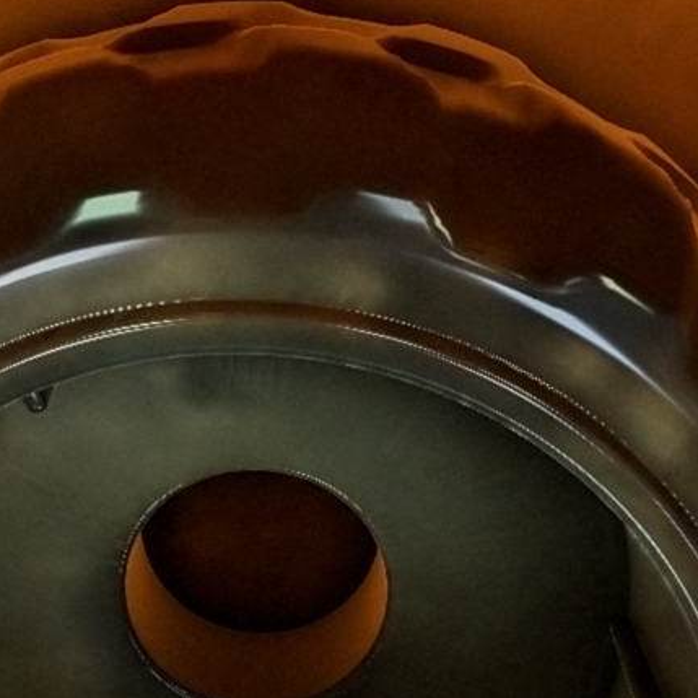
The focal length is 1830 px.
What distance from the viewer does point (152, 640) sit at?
0.335 ft

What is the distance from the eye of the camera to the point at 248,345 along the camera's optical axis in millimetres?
72

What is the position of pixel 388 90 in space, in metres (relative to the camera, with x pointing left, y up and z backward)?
(-0.002, 0.010, -0.074)

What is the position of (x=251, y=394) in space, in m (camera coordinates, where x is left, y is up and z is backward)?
(0.005, -0.002, -0.095)

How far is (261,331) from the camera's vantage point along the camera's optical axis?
0.072m

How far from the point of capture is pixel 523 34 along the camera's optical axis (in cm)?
10.1

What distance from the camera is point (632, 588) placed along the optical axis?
9.8cm

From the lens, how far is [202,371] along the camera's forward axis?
0.311ft

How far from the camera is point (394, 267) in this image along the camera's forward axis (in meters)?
0.072

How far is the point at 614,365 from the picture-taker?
0.073 m

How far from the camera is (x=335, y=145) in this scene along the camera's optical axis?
7.2cm
